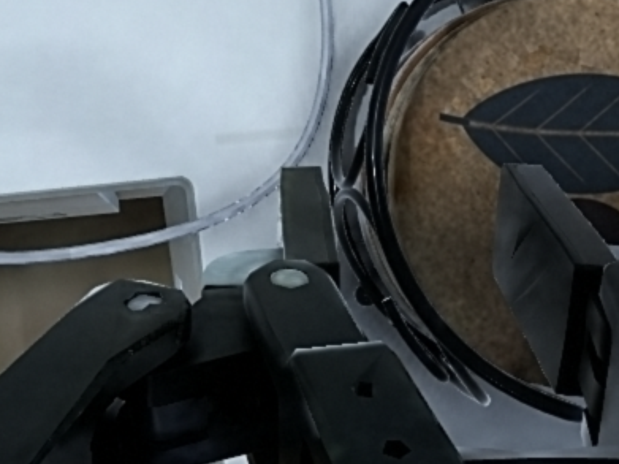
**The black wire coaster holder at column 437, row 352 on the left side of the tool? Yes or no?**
No

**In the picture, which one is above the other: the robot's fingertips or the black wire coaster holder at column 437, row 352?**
The robot's fingertips appear above the black wire coaster holder at column 437, row 352 in the picture.

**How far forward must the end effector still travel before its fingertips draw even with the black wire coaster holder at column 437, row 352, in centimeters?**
Close to 6.7 cm.

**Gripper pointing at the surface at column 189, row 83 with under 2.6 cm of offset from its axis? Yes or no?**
No

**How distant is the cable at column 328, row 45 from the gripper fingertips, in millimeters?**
109 mm from the fingertips.

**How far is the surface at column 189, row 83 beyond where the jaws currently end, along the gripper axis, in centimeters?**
Roughly 10.5 cm ahead of the tips.

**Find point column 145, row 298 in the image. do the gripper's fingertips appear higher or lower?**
In the image, the gripper's fingertips appear higher than point column 145, row 298.

